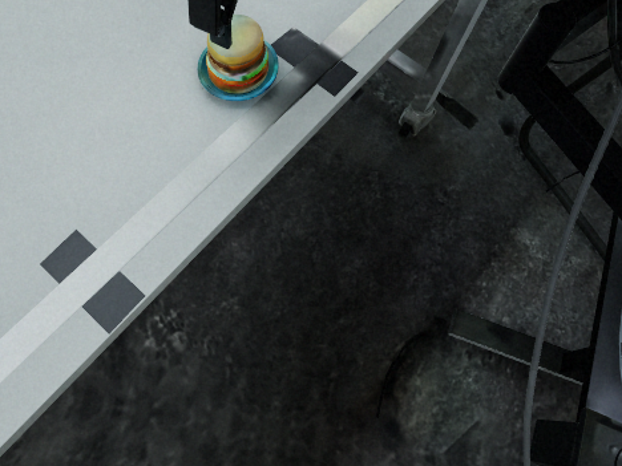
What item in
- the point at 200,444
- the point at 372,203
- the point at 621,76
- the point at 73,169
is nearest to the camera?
the point at 621,76

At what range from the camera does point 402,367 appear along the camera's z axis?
1275 millimetres

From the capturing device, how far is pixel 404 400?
1250 mm

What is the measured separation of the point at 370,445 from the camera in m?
1.21

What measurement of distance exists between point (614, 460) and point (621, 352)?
0.359 ft

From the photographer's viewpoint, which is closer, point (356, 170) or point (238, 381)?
point (238, 381)

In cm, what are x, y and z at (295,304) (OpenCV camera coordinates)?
(-4.1, 18.4, 131.0)

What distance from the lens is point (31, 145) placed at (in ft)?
1.81

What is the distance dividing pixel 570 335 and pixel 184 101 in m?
1.18

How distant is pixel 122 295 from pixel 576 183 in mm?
1378

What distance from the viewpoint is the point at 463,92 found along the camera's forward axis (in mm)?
1564

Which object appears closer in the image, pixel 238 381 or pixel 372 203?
pixel 238 381

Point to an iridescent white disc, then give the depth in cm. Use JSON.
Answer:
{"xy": [231, 80], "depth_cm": 55.9}

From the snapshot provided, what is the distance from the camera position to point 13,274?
503mm

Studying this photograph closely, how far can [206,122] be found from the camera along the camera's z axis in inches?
22.66

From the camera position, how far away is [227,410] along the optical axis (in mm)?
1213

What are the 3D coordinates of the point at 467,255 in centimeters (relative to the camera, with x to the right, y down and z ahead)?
(42.0, 6.0, 138.5)

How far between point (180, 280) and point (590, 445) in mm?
1008
